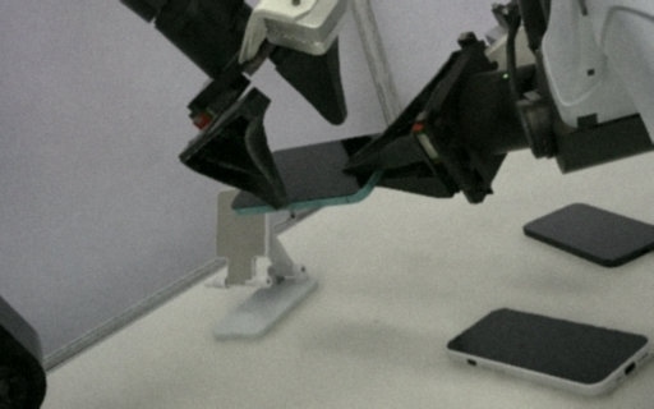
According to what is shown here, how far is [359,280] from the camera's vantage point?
3.206 ft

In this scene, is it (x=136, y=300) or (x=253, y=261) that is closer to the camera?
(x=253, y=261)

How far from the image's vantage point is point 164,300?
3.692ft

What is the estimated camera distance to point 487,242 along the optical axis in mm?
975

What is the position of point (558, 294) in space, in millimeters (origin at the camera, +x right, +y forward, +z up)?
(195, 823, -76)

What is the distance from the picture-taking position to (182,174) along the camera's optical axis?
3.862ft

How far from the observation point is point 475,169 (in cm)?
67.0

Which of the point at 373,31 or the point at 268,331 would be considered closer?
the point at 268,331

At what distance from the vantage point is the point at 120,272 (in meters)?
1.126

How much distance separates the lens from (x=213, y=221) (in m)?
1.209

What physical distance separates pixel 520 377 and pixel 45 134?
1.980 ft

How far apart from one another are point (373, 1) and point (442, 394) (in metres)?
0.745

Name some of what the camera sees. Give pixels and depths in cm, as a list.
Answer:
- white phone stand (254, 312): 95.4 cm

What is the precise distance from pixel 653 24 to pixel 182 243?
942 millimetres

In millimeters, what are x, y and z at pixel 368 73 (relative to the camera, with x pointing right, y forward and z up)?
(58, 1372, 184)

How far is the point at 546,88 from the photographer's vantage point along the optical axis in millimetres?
531

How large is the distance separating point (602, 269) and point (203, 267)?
20.07 inches

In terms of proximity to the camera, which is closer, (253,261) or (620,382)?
(620,382)
